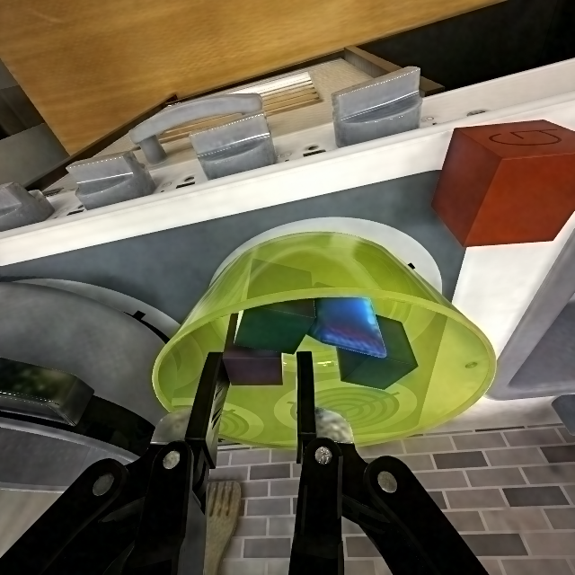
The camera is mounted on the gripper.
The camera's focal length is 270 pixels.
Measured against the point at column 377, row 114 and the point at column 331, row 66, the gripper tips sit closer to the point at column 377, row 114.
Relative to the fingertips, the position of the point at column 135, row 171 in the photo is higher.
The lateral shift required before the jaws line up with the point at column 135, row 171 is 2.6 inches left.
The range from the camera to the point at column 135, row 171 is 5.6 inches.
